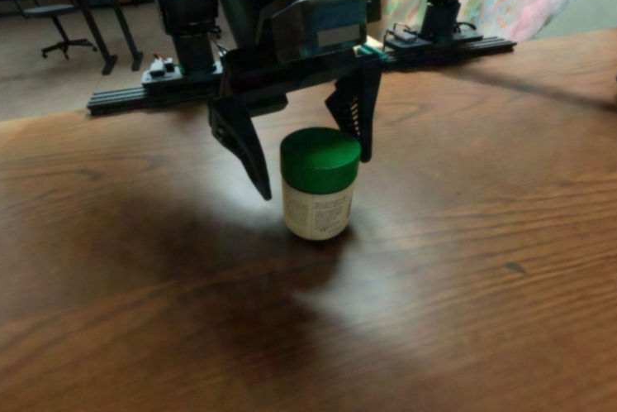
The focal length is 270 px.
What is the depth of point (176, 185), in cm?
33.3
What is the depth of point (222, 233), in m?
0.28
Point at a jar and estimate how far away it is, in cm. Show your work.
Pixel: (327, 220)
Edge pixels: (283, 207), (350, 210)
Span in pixels = √((350 − 283)² + (210 − 207)²) = 67 px
Actual span ≈ 6.1 cm
Depth = focal length × actual span ÷ span in pixels = 270 × 6.1 ÷ 67 = 24.6 cm
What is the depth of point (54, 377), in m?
0.19
